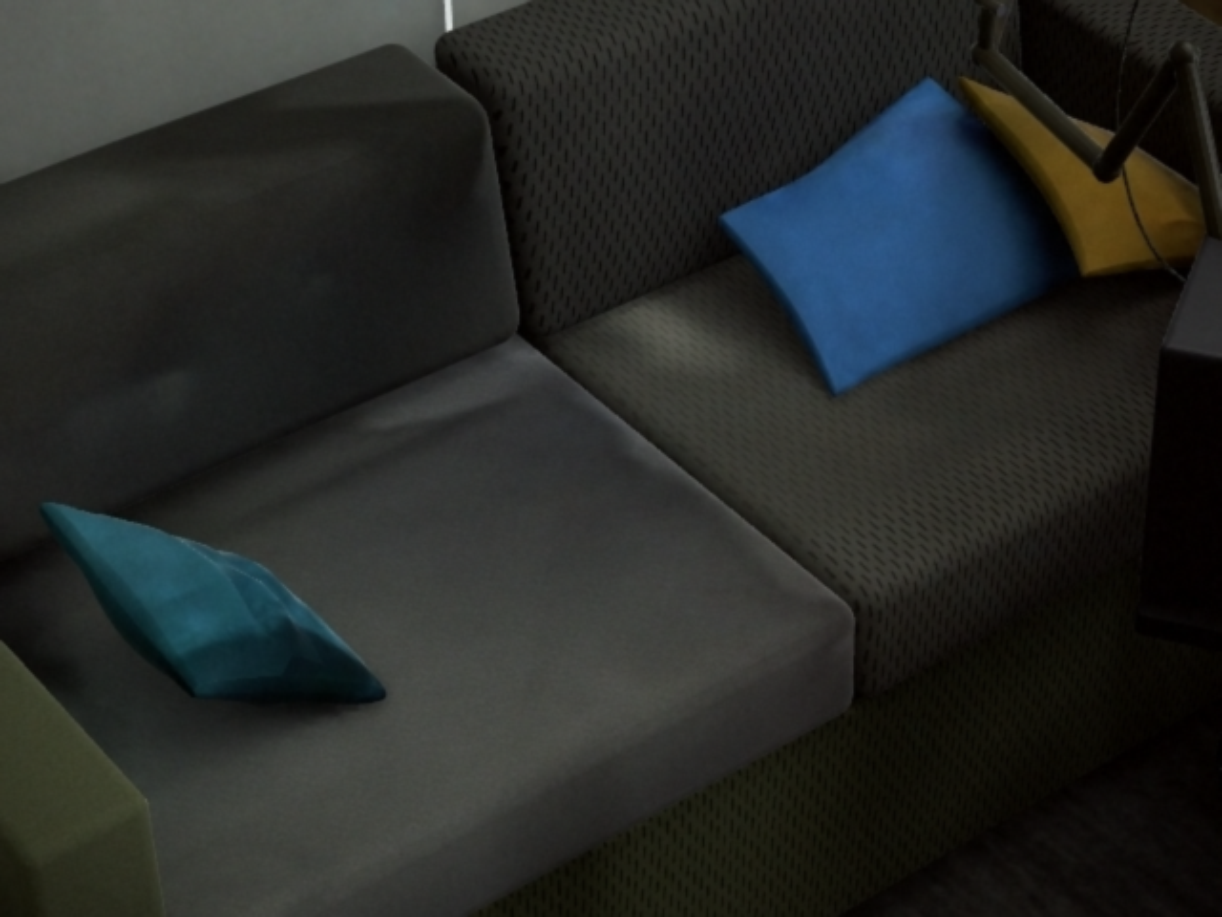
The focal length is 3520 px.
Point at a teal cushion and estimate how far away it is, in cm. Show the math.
Pixel: (264, 648)
Edge pixels: (73, 508), (316, 702)
Size in the image = sqrt((316 - 73)^2 + (702 - 508)^2) = 311 px
Physical size: about 27.8 cm
Distance from the camera = focal length * physical size / size in the image = 3520 * 27.8 / 311 = 314.6 cm
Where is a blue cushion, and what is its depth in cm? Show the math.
Pixel: (886, 247)
Edge pixels: (840, 147), (963, 334)
Size in the image = sqrt((963 - 840)^2 + (334 - 147)^2) = 224 px
Physical size: about 24.1 cm
Distance from the camera = focal length * physical size / size in the image = 3520 * 24.1 / 224 = 378.7 cm
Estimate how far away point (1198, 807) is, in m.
3.691
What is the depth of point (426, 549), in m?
3.350
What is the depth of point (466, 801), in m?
3.084
